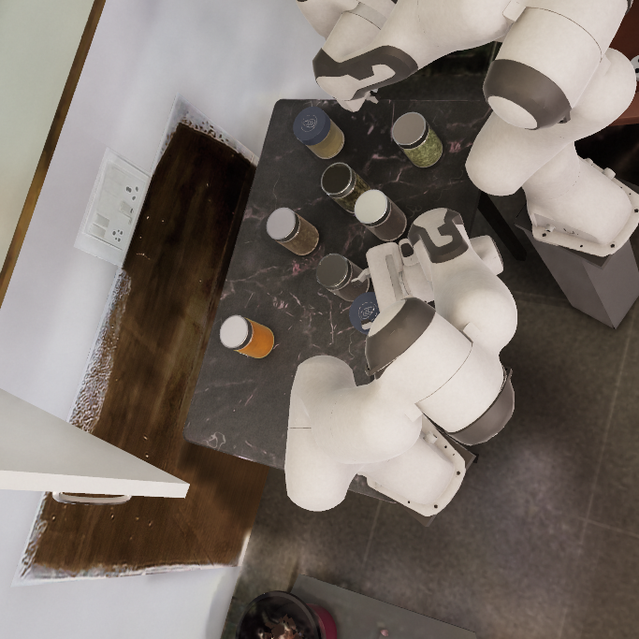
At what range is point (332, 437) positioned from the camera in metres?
1.005

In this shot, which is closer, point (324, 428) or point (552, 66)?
point (552, 66)

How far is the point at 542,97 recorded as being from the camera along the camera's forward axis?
2.650ft

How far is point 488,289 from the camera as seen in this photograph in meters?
0.953

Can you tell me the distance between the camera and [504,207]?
229.3 cm

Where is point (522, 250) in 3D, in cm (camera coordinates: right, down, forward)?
(61.6, -21.0, 217.5)

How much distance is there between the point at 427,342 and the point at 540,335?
1.358 meters

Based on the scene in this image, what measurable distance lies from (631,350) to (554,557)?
0.614 meters

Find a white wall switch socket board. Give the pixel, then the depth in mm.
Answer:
(118,195), 1687 mm

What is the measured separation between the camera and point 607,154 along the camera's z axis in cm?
217.8

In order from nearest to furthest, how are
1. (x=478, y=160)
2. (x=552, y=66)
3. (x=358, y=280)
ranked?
(x=552, y=66) < (x=478, y=160) < (x=358, y=280)

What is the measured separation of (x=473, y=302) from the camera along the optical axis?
0.943m

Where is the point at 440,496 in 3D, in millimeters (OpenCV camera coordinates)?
(238, 348, 1408)

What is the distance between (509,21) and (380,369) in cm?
44.1

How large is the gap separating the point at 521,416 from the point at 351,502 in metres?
0.606

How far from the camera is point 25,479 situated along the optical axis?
2.267 ft

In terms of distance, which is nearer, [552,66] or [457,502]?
[552,66]

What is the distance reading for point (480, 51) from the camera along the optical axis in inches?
97.39
